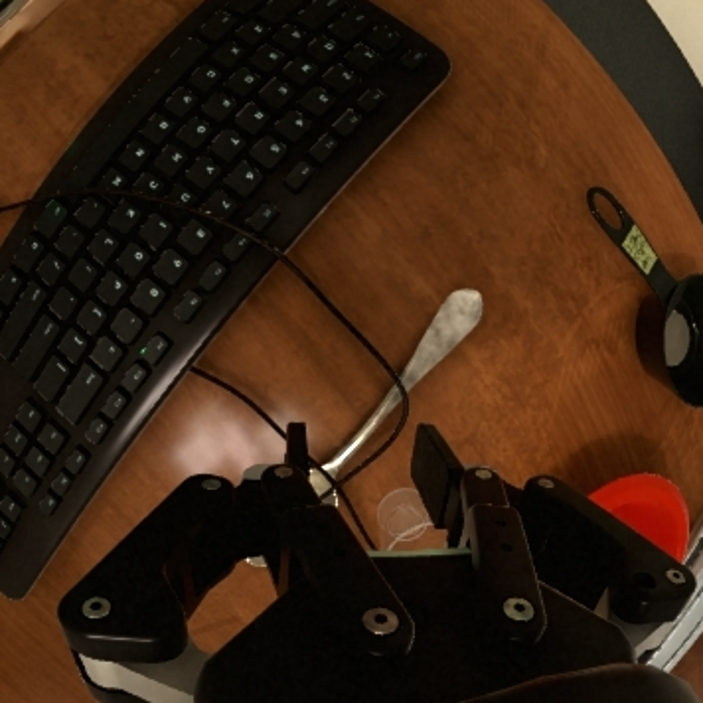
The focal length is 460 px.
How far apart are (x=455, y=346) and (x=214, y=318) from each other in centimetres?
13.3

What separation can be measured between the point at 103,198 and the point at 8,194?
0.251 ft

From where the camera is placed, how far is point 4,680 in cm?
24.7

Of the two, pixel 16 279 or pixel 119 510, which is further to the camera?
pixel 119 510

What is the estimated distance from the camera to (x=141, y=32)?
0.21m

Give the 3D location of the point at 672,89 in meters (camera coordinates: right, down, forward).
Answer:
(1.035, -0.838, 1.058)

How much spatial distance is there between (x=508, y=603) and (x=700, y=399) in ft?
0.92

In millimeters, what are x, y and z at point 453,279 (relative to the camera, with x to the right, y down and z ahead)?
(58, -41, 255)

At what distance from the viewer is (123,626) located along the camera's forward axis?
0.06m

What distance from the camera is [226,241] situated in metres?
0.22

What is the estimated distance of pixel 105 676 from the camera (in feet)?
0.19

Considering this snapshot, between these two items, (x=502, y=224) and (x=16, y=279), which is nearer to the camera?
(x=16, y=279)

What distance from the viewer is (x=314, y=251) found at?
24.4cm

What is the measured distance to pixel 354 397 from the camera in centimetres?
25.5

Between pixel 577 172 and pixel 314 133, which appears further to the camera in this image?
pixel 577 172

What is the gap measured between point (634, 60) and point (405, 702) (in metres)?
1.62

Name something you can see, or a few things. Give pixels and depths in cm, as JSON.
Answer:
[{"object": "black measuring cup", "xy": [700, 364], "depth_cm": 27.3}]

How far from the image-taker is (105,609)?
0.06 metres
